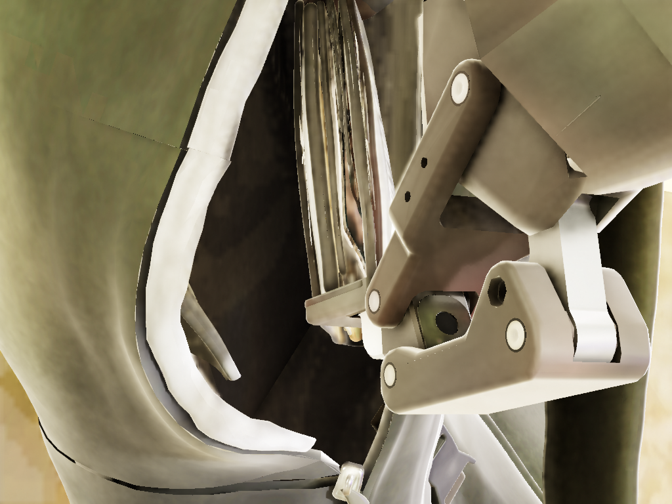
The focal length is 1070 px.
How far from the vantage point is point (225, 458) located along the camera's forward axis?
31.0 centimetres

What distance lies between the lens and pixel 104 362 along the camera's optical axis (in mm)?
313

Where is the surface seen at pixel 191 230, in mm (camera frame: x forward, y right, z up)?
(272, -37, 5)

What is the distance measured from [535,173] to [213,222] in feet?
1.271

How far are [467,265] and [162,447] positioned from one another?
13.3 cm

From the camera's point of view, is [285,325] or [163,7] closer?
[163,7]

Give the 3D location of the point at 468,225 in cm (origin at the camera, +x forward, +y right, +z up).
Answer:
(22.9, 2.8, 0.6)

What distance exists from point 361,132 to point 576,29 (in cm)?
12.7

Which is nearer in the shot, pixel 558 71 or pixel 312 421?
pixel 558 71

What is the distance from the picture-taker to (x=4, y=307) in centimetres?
34.2

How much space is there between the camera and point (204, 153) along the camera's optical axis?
267mm

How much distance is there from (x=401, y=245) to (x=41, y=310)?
141 millimetres

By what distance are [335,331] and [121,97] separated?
3.95 inches

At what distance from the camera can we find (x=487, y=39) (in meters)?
0.173

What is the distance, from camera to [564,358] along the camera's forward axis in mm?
190

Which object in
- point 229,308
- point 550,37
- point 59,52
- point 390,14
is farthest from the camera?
point 229,308

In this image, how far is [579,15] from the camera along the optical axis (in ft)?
0.515

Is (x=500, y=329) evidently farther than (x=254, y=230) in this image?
No

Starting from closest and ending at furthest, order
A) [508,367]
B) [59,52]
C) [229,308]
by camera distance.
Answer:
1. [508,367]
2. [59,52]
3. [229,308]

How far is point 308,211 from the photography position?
28.2 cm

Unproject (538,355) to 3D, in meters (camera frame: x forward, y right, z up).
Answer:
(0.188, 0.036, -0.018)

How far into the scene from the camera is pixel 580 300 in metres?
0.196
